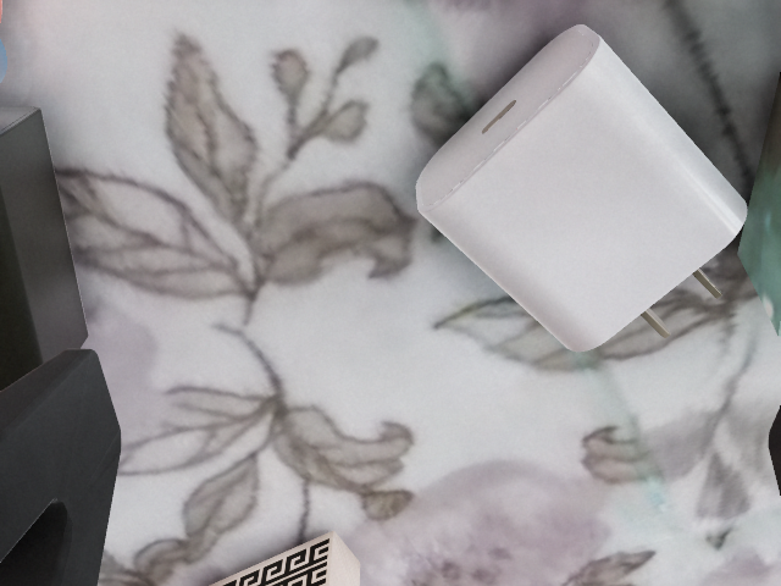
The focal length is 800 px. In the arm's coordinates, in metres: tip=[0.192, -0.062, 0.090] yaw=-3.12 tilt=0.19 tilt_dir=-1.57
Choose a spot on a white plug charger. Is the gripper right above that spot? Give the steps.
White plug charger: pixel (579, 205)
Spot straight below the gripper: (418, 143)
Offset right in the image ≈ 0.026 m
Offset up in the image ≈ -0.003 m
Image right, in the arm's axes = (cos(yaw), sin(yaw)) = (cos(-3.12), sin(-3.12)) = (-1.000, -0.022)
Image up, in the arm's axes = (-sin(yaw), cos(yaw)) = (0.022, -1.000)
Move = offset right · image right + offset up · image up = 0.026 · (-1.000, -0.022) + (-0.003) · (0.022, -1.000) = (-0.026, 0.002) m
Goal = tip + move = (0.192, -0.062) + (-0.026, 0.002) = (0.166, -0.060) m
Length of the move = √((-0.026)² + 0.002²) = 0.026 m
Lined up (within 0.02 m)? 0.026 ≥ 0.02, so no
